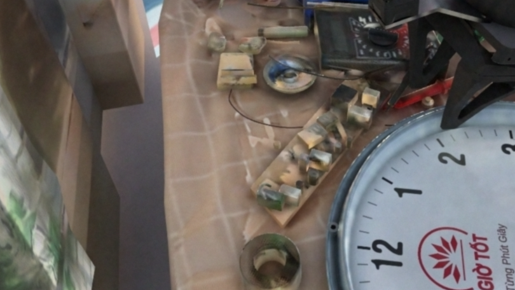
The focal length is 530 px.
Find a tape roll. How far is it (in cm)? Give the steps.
Location: (276, 246)
Endpoints: (240, 275), (300, 262)
Size in pixels = sqrt((300 - 240)^2 + (275 - 262)^2) = 61 px
Actual size ≈ 4.1 cm
Distance = focal length * actual size / size in pixels = 530 * 4.1 / 61 = 35.6 cm
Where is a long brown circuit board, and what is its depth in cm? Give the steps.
Location: (318, 145)
Endpoints: (300, 129), (337, 161)
Size in pixels = sqrt((337 - 300)^2 + (161 - 129)^2) = 49 px
Actual size ≈ 4.5 cm
Distance = focal length * actual size / size in pixels = 530 * 4.5 / 49 = 48.7 cm
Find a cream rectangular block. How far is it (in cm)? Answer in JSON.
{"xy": [232, 72], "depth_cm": 51.9}
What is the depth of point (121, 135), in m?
1.10
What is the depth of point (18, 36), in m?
0.61
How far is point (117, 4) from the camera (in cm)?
102.9
